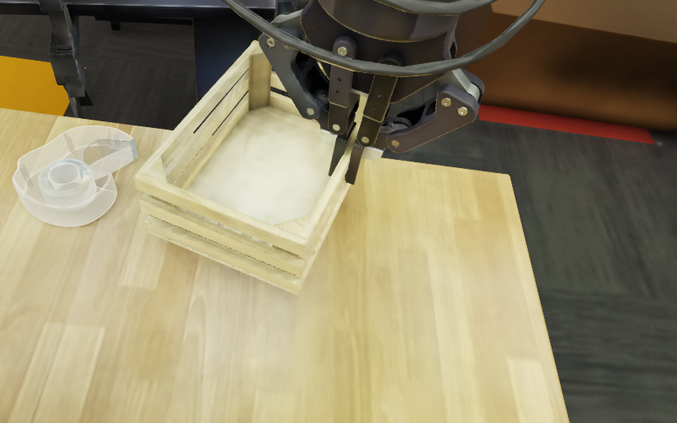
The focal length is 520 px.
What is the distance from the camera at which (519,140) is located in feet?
5.46

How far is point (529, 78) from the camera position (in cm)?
164.6

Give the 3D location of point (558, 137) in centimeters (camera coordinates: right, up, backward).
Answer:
(71.6, 24.1, -170.8)

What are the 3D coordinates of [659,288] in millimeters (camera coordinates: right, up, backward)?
(857, -207, -1408)

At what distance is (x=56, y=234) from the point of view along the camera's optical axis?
396 mm

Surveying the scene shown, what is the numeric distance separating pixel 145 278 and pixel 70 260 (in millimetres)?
58

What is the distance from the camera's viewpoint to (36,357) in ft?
1.12

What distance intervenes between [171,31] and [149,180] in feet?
5.09

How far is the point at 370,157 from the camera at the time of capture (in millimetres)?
332

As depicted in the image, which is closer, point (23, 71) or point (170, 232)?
point (170, 232)

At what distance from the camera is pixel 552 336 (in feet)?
4.14

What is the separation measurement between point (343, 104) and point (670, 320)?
139.6 centimetres

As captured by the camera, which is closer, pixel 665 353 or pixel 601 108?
pixel 665 353

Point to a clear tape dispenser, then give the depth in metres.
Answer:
(87, 173), 0.403 metres

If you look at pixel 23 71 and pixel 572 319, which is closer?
pixel 572 319

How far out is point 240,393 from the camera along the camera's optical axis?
0.35 meters

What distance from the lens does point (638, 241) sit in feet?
4.91

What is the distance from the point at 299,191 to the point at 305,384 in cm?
13.8
